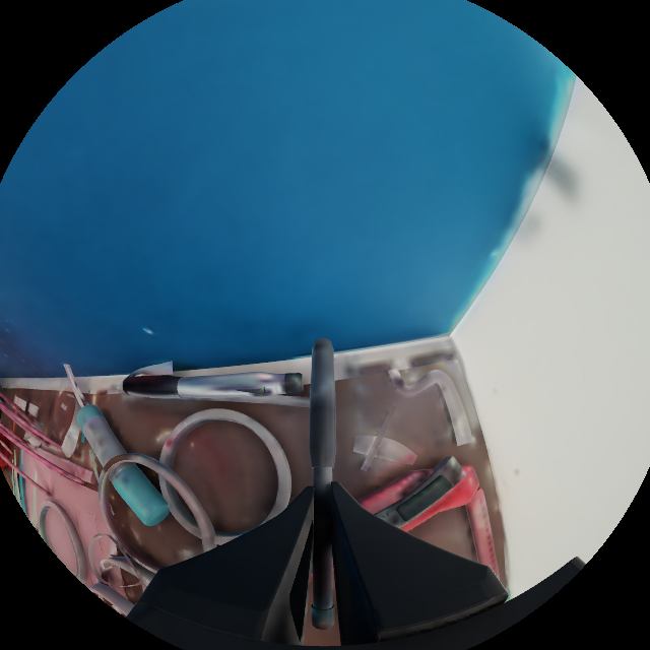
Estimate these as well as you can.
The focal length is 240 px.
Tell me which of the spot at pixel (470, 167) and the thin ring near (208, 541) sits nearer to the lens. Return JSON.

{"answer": "spot at pixel (470, 167)"}

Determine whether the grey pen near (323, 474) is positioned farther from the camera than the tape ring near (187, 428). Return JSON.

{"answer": false}

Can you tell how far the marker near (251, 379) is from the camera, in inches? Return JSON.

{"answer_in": 5.7}

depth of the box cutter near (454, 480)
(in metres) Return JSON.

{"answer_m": 0.105}

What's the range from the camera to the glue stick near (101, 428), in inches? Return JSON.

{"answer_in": 4.6}

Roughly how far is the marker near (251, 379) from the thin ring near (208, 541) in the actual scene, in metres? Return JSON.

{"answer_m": 0.106}

